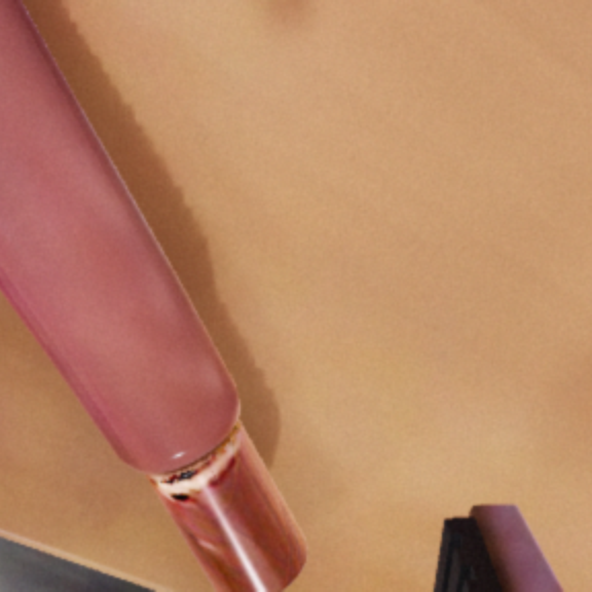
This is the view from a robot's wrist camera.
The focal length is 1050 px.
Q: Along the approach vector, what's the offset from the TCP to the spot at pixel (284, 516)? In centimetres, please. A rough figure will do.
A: 3
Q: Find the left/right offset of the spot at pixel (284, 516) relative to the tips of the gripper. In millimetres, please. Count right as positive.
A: 17
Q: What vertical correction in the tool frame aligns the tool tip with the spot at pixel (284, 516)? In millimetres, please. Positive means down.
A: 21
